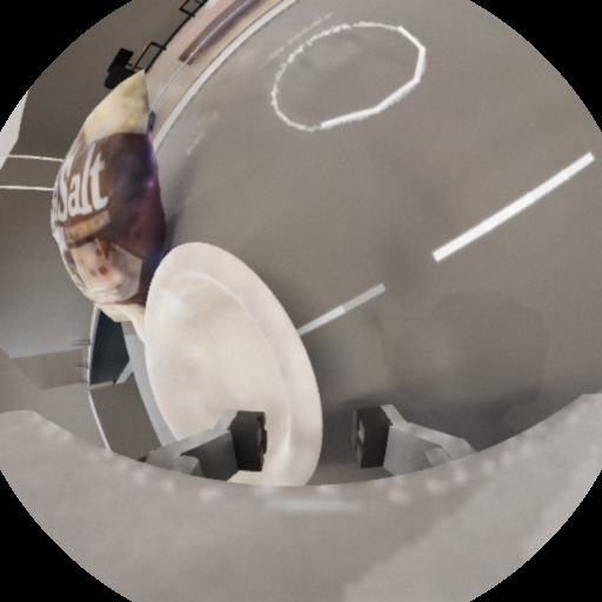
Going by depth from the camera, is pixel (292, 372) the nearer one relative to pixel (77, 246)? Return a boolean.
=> true
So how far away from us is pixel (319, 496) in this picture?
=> That's 0.030 m.
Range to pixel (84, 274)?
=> I'd say 0.159 m.
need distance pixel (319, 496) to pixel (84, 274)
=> That's roughly 0.252 m.
